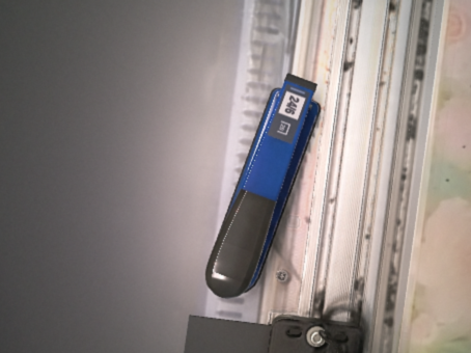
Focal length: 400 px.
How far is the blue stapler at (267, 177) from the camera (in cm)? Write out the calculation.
Real size ≈ 15.3 cm
Endpoints: (223, 297), (304, 79)
Size in pixels = sqrt((304 - 223)^2 + (297 - 79)^2) = 233 px
Distance = focal length * real size / size in pixels = 400 * 15.3 / 233 = 26.3 cm
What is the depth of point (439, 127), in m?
0.317
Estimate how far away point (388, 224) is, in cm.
33.5
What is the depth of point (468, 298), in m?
0.316
